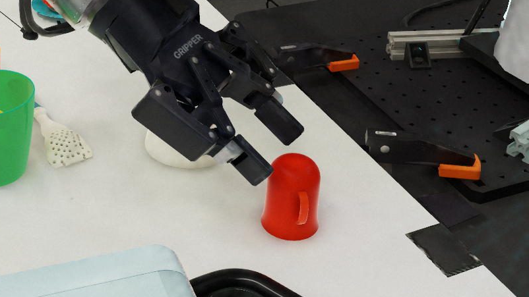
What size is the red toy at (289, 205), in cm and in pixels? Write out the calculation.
Physical size ≈ 6.7 cm
Edge pixels: (288, 240), (292, 152)
Size in pixels = √((292 − 288)² + (240 − 152)²) = 88 px
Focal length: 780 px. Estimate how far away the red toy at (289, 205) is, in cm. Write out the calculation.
Depth = focal length × physical size ÷ size in pixels = 780 × 6.7 ÷ 88 = 59.4 cm
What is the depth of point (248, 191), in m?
0.647
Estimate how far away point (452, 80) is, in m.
0.846
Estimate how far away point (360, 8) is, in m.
1.043
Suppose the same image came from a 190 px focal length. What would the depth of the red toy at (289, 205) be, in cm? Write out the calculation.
Depth = focal length × physical size ÷ size in pixels = 190 × 6.7 ÷ 88 = 14.5 cm
